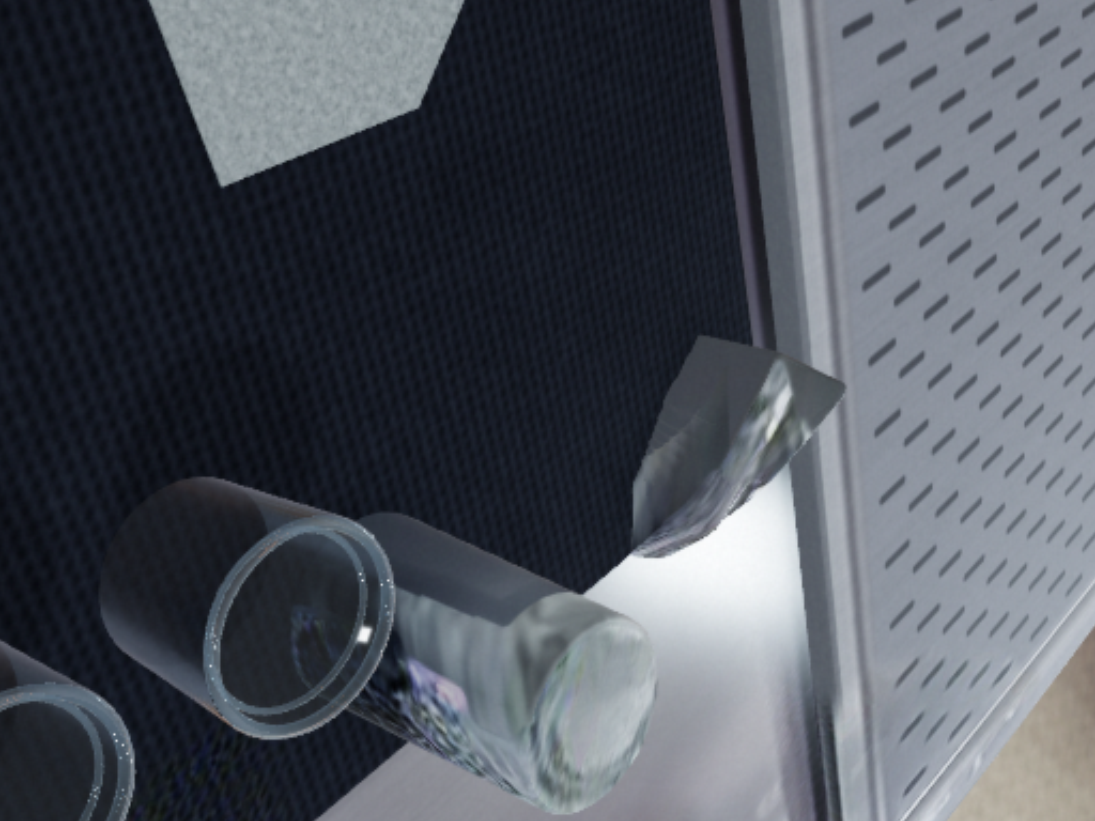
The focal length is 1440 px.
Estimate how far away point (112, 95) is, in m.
0.521
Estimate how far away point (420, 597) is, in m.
0.602
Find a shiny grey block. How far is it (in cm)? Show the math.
Position in the image: (719, 392)
Edges: (676, 551), (777, 350)
Span in the image = √((777 - 676)² + (551 - 350)²) = 225 px
Real span ≈ 12.3 cm
Depth = focal length × real span / span in the image = 1440 × 12.3 / 225 = 78.7 cm
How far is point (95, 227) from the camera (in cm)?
52.7
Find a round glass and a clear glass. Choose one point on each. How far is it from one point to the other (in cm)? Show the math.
Round glass: at (525, 678), depth ≈ 55.6 cm
Clear glass: at (302, 636), depth ≈ 54.1 cm
Difference in the image plane ≈ 8.5 cm
Depth difference = 55.6 - 54.1 = 1.5 cm
Distance = √(difference in the image plane² + depth difference²) = √(8.5² + 1.5²) = 8.6 cm
